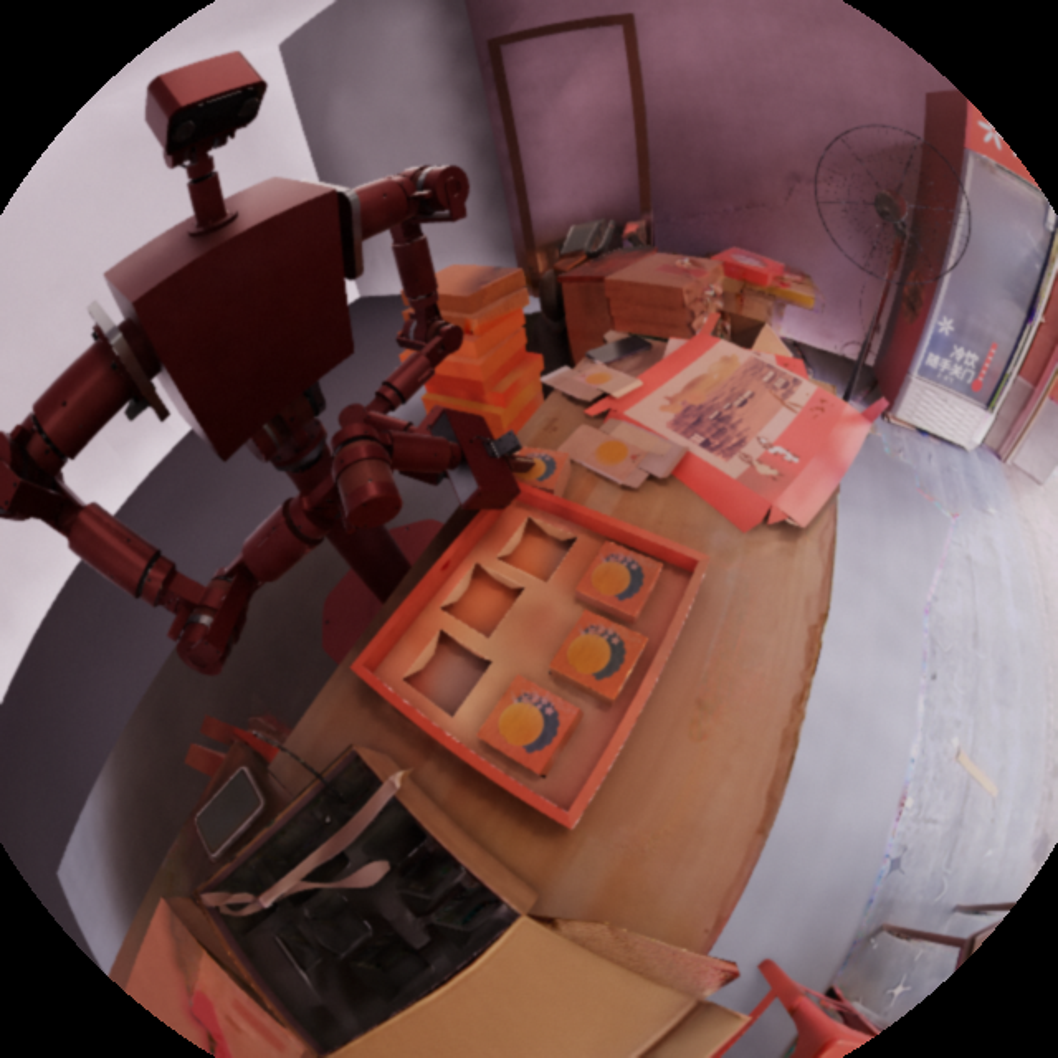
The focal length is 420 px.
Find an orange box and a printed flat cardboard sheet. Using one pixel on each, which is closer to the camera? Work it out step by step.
Orange box: pixel (584, 667), depth ≈ 45.3 cm
Printed flat cardboard sheet: pixel (772, 435), depth ≈ 67.2 cm
Comparison: 45.3 < 67.2
Closer to the camera: orange box
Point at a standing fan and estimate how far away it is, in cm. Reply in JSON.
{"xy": [881, 207], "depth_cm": 81.8}
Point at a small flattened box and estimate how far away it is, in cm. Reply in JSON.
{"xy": [604, 460], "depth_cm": 71.2}
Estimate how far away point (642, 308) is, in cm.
136.8
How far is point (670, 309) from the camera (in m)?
1.317
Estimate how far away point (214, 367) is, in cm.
39.8
